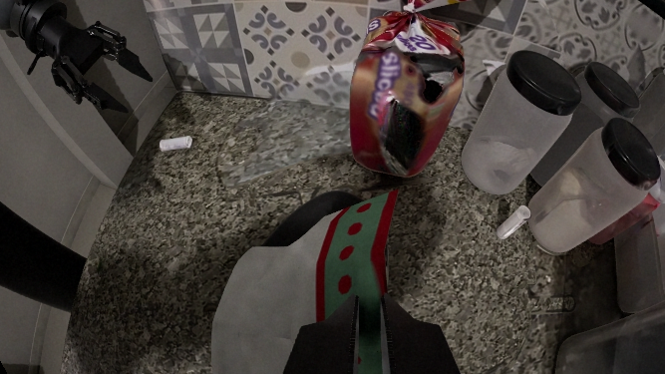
TCP to the translucent jar located at 506,162 along tool axis (mm) ... 207
gripper move to the red bread bag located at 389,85 (L/R, U/D, F/B) (mm; count right and up and forward as positive) ... (19, 115, 157)
side offset from the fingertips to the translucent jar located at 506,162 (mm; positive means right) ... 160
